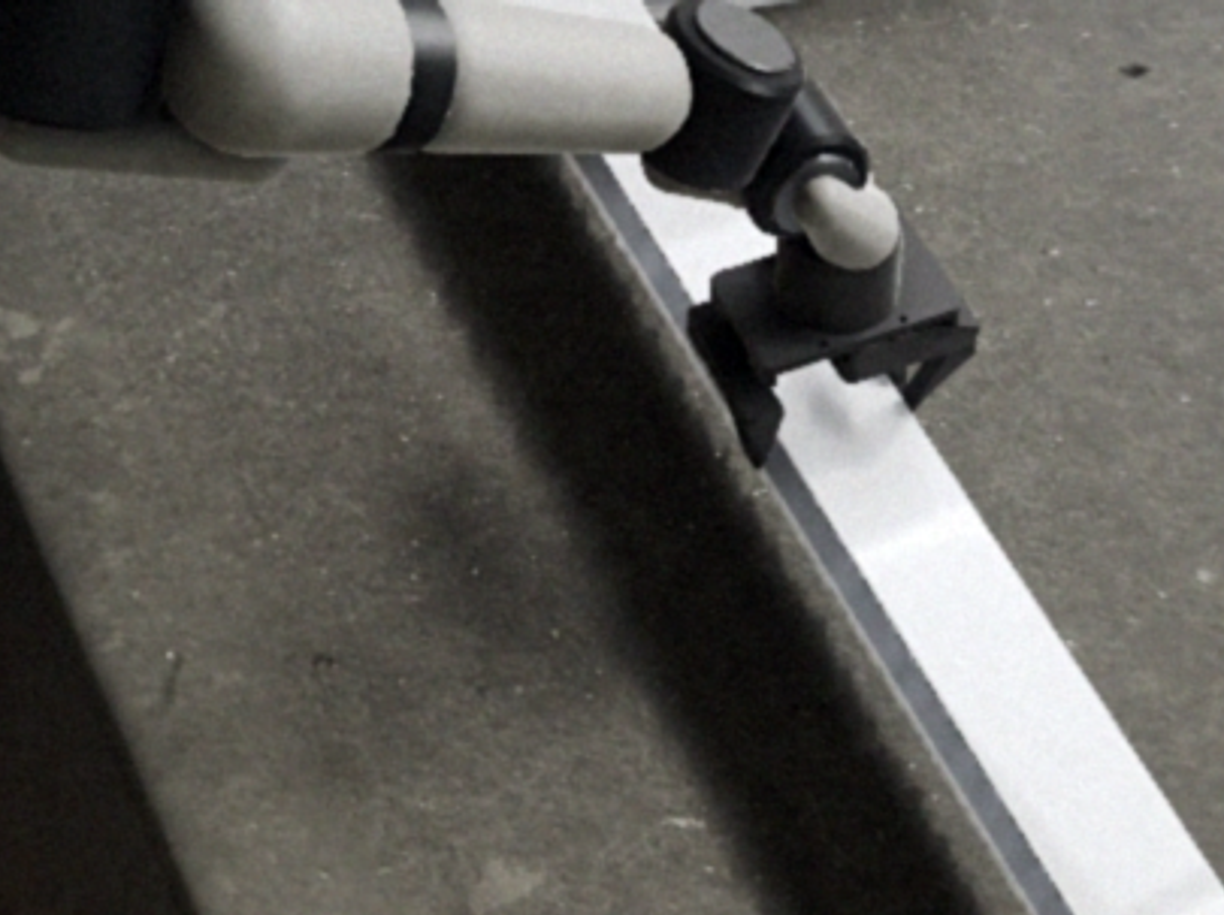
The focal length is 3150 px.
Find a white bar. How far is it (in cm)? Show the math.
Location: (929, 605)
Edges: (950, 787), (1097, 691)
Size in the image = √((1097 − 950)² + (787 − 691)²) = 176 px
Actual size ≈ 8.0 cm
Depth = focal length × actual size ÷ size in the image = 3150 × 8.0 ÷ 176 = 143.2 cm
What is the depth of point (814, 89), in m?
1.353
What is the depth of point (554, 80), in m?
1.218
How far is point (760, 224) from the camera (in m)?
1.349
